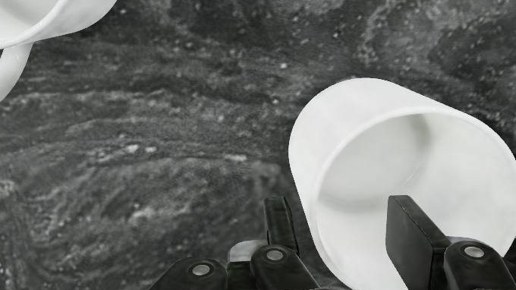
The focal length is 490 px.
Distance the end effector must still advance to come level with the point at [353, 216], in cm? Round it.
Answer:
8
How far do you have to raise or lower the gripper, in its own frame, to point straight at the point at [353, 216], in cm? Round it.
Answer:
4 down
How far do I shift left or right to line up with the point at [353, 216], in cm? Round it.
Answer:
3 to the right
